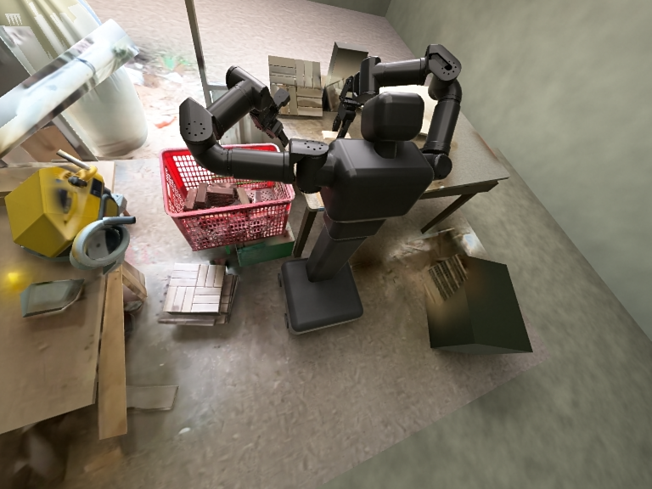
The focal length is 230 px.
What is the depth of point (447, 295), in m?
1.66
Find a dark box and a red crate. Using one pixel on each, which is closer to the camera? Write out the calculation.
Dark box: pixel (467, 317), depth ≈ 145.8 cm
Red crate: pixel (166, 160), depth ≈ 121.6 cm
Depths: 121.6 < 145.8
Closer to the camera: red crate
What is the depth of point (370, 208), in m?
0.76
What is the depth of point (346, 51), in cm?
114.8
